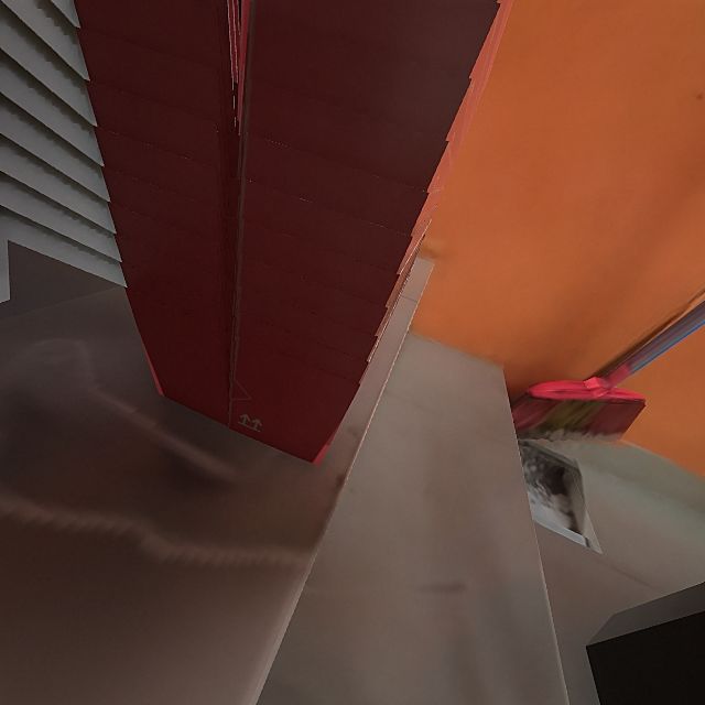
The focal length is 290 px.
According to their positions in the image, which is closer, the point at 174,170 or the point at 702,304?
the point at 174,170

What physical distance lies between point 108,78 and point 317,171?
0.075 m

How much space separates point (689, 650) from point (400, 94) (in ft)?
1.759

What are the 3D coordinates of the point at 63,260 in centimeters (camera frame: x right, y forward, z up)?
(-11.1, 11.0, 3.5)

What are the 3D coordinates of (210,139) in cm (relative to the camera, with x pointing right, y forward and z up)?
(-4.4, 8.9, 6.7)

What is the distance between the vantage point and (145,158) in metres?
0.099

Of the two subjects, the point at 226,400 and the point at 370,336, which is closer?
the point at 370,336

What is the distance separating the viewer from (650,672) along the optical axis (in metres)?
0.309

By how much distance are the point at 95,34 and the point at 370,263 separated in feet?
0.348

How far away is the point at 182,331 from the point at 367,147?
0.111 meters

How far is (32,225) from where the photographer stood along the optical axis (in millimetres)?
102

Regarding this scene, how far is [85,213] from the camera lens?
109 millimetres

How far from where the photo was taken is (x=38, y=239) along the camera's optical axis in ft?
0.338

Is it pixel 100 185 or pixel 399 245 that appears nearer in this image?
pixel 399 245

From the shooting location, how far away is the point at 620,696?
32.5 centimetres

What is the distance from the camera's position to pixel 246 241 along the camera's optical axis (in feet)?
0.333

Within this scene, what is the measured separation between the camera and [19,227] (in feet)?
0.323
